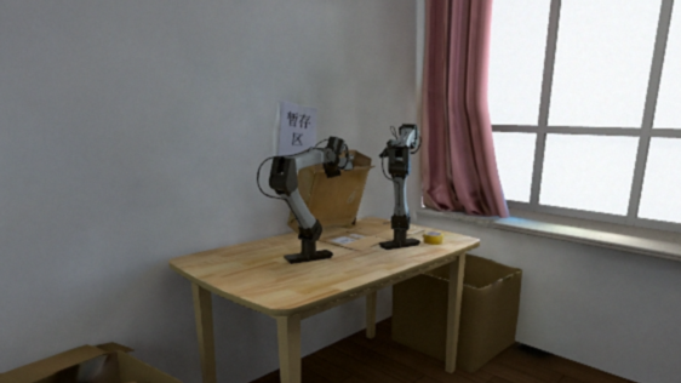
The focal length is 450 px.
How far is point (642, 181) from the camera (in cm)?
267.1
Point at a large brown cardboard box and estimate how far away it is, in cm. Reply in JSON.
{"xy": [481, 316], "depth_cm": 240.5}
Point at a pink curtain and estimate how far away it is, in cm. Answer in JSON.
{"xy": [463, 99], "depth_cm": 259.9}
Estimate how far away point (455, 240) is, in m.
2.28
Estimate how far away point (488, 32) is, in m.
2.47
